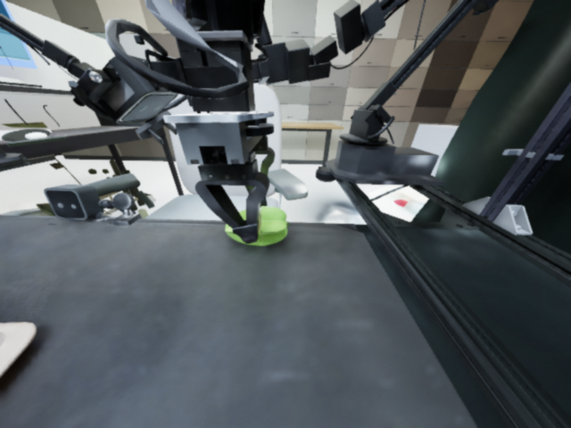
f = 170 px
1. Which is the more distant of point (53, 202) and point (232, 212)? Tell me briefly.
Point (53, 202) is the more distant one.
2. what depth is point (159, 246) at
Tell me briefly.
The depth is 211 mm.
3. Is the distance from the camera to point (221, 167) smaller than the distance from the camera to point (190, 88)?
Nope
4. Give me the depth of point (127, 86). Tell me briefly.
Depth: 129 mm.
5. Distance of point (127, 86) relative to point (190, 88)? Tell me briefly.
~98 mm
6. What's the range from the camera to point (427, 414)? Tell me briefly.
I'd estimate 98 mm.
